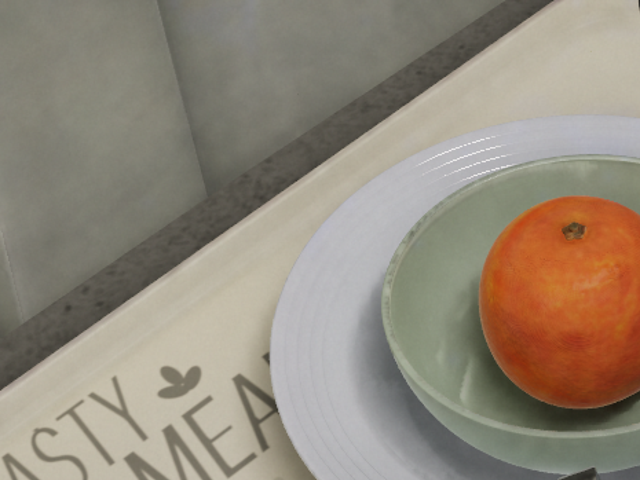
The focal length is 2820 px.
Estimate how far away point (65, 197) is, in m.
1.124
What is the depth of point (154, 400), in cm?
108.8
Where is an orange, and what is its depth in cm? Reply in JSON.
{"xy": [595, 268], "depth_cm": 100.0}
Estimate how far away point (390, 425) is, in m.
1.042
